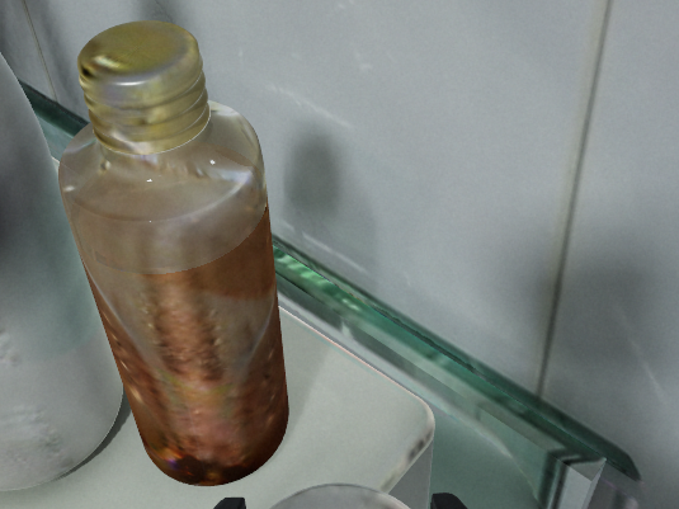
Current distance from fingertips to the reddish-brown liquid bottle located at (218, 405)? Reply in plain English.
Answer:
Measured at the fingertips, my distance to the reddish-brown liquid bottle located at (218, 405) is 0.116m.
